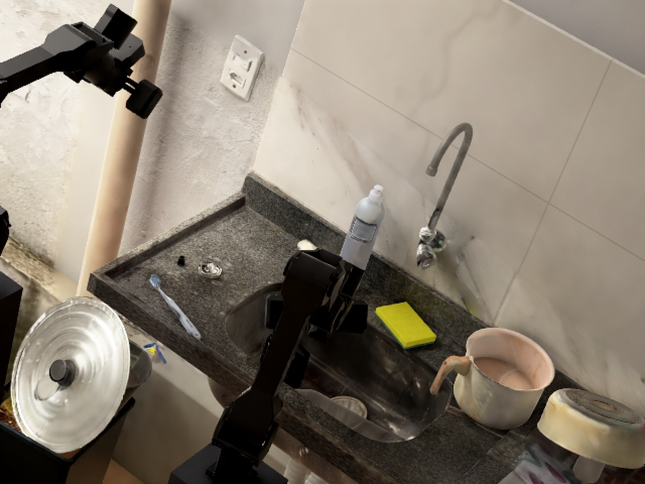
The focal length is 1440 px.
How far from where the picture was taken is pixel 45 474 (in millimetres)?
3122

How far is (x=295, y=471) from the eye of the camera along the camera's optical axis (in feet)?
9.226

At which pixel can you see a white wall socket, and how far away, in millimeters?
(248, 59), 2874 millimeters

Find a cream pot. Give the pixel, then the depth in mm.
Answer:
(504, 389), 2565 mm

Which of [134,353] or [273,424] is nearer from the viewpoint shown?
[273,424]

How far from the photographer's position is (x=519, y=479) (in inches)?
98.87

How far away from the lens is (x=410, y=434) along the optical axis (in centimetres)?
279.7

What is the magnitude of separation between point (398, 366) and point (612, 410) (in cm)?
44.4

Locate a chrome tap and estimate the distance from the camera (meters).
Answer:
[430,258], 2.669 meters

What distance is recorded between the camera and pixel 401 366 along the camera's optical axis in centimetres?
278.9

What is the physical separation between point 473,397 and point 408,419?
238mm

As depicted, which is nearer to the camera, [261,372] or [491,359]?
[261,372]

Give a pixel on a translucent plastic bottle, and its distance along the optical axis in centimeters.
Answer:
(357, 249), 277.1 centimeters

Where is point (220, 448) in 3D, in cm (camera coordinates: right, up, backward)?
(-16.3, -32.9, -230.1)

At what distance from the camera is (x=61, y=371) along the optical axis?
3.081 metres

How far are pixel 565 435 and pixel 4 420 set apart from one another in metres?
1.300

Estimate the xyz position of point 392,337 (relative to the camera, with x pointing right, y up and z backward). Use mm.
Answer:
(134, -183, -2765)

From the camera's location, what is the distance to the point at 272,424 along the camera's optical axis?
2287mm

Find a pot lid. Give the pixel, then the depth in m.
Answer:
(57, 380), 3.081 m

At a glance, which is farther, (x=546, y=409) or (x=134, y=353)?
(x=134, y=353)

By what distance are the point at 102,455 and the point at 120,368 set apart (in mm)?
320

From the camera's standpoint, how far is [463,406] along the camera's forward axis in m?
2.631
